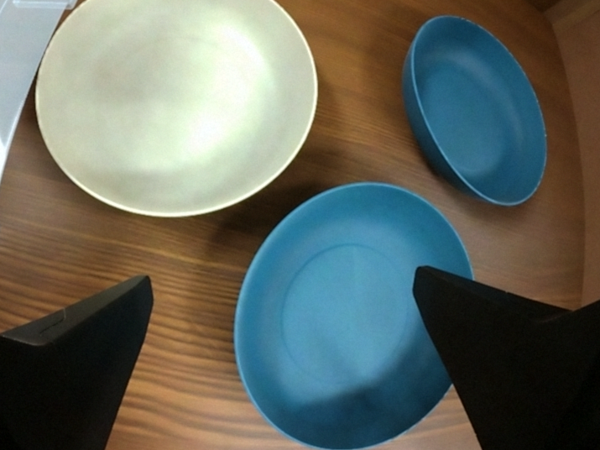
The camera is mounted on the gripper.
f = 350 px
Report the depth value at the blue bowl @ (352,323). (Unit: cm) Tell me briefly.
Roughly 28.0 centimetres.
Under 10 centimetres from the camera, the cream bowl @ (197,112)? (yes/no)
no
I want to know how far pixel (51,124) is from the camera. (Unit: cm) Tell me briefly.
Roughly 19.0 centimetres from the viewpoint.
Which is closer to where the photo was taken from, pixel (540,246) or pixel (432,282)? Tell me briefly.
Closer: pixel (432,282)
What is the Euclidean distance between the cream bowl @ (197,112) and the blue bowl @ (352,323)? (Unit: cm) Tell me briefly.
Roughly 21.0 centimetres.
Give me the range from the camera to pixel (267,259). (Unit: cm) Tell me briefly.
Looks like 25.2 centimetres.
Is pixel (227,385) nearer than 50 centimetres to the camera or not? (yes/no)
yes
